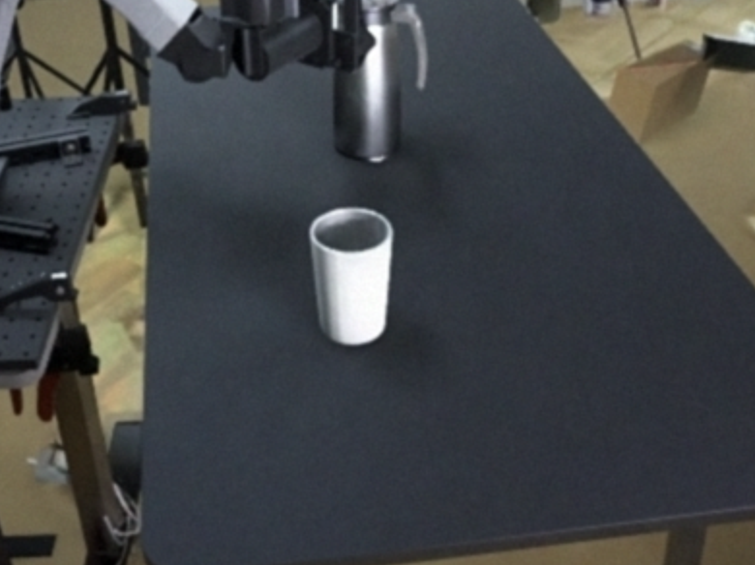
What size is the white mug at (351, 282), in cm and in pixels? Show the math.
Physical size ≈ 14.4 cm
Edge pixels: (351, 209), (351, 344)
Size in pixels = 344 − 209 = 135 px
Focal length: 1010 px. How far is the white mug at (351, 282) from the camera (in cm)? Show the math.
Distance = focal length × physical size / size in pixels = 1010 × 14.4 / 135 = 107.7 cm
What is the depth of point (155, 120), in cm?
153.8
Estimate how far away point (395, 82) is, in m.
1.366
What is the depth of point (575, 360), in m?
1.047
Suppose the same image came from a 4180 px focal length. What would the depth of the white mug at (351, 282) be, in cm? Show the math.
Distance = focal length × physical size / size in pixels = 4180 × 14.4 / 135 = 445.9 cm
